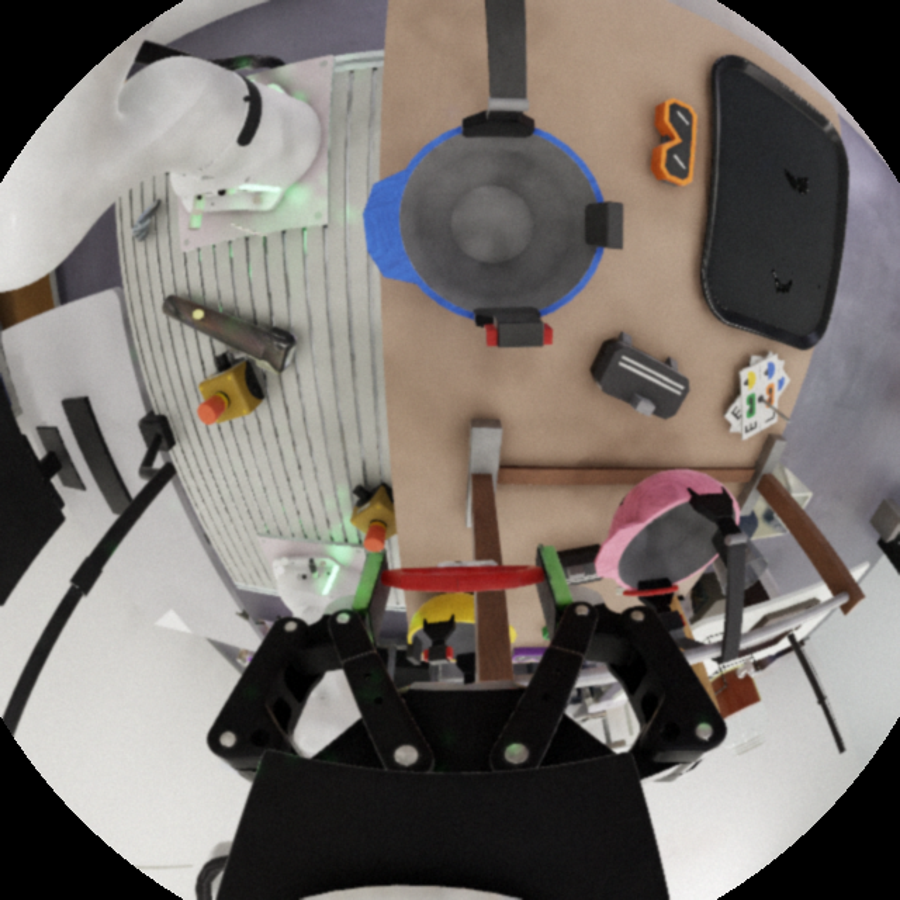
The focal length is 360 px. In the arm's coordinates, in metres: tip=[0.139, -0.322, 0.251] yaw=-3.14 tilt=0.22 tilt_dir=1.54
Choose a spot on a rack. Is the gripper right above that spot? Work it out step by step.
Rack: pixel (478, 480)
Where the gripper would land: (459, 368)
Gap right in the image: about 0.016 m
Gap up in the image: about -0.117 m
Image right, in the arm's axes = (cos(yaw), sin(yaw)) = (cos(-3.14), sin(-3.14)) = (-1.000, -0.002)
Image up, in the arm's axes = (-sin(yaw), cos(yaw)) = (0.002, -1.000)
Move = gap right * image right + gap up * image up = 0.016 * (-1.000, -0.002) + (-0.117) * (0.002, -1.000) = (-0.016, 0.117) m
Target = tip + move = (0.139, -0.322) + (-0.016, 0.117) = (0.123, -0.205) m
Length of the move = sqrt((-0.016)^2 + 0.117^2) = 0.118 m
Lined up (within 0.02 m)? 0.118 >= 0.02, so no
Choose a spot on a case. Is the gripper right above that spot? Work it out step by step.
Case: pixel (639, 378)
Where the gripper would land: (459, 368)
Gap right in the image: about 0.185 m
Gap up in the image: about 0.001 m
Image right, in the arm's axes = (cos(yaw), sin(yaw)) = (cos(-3.14), sin(-3.14)) = (-1.000, -0.002)
Image up, in the arm's axes = (-sin(yaw), cos(yaw)) = (0.002, -1.000)
Move = gap right * image right + gap up * image up = 0.185 * (-1.000, -0.002) + 0.001 * (0.002, -1.000) = (-0.185, -0.001) m
Target = tip + move = (0.139, -0.322) + (-0.185, -0.001) = (-0.046, -0.323) m
Length of the move = sqrt((-0.185)^2 + (-0.001)^2) = 0.185 m
Lined up (within 0.02 m)? 0.185 >= 0.02, so no
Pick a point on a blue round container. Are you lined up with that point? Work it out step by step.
Blue round container: pixel (515, 184)
Where the gripper would land: (459, 368)
Gap right in the image: about 0.059 m
Gap up in the image: about 0.184 m
Image right, in the arm's axes = (cos(yaw), sin(yaw)) = (cos(-3.14), sin(-3.14)) = (-1.000, -0.002)
Image up, in the arm's axes = (-sin(yaw), cos(yaw)) = (0.002, -1.000)
Move = gap right * image right + gap up * image up = 0.059 * (-1.000, -0.002) + 0.184 * (0.002, -1.000) = (-0.059, -0.184) m
Target = tip + move = (0.139, -0.322) + (-0.059, -0.184) = (0.080, -0.506) m
Length of the move = sqrt((-0.059)^2 + (-0.184)^2) = 0.193 m
Lined up (within 0.02 m)? 0.193 >= 0.02, so no
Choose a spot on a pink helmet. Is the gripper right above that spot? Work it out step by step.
Pink helmet: pixel (702, 522)
Where the gripper would land: (459, 368)
Gap right in the image: about 0.292 m
Gap up in the image: about -0.157 m
Image right, in the arm's axes = (cos(yaw), sin(yaw)) = (cos(-3.14), sin(-3.14)) = (-1.000, -0.002)
Image up, in the arm's axes = (-sin(yaw), cos(yaw)) = (0.002, -1.000)
Move = gap right * image right + gap up * image up = 0.292 * (-1.000, -0.002) + (-0.157) * (0.002, -1.000) = (-0.292, 0.156) m
Target = tip + move = (0.139, -0.322) + (-0.292, 0.156) = (-0.153, -0.166) m
Length of the move = sqrt((-0.292)^2 + 0.156^2) = 0.331 m
Lined up (within 0.02 m)? 0.331 >= 0.02, so no
